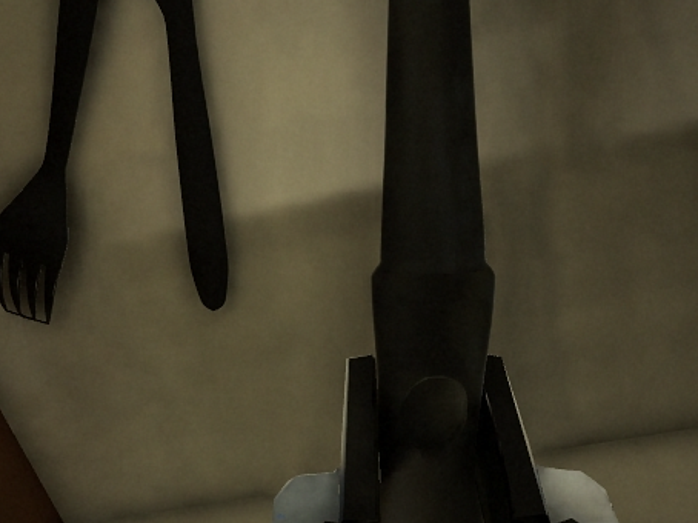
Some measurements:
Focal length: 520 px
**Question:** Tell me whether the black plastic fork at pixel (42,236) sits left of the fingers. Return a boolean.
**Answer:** true

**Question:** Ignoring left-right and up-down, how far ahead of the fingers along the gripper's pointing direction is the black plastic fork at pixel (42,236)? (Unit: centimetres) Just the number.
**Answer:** 4.9

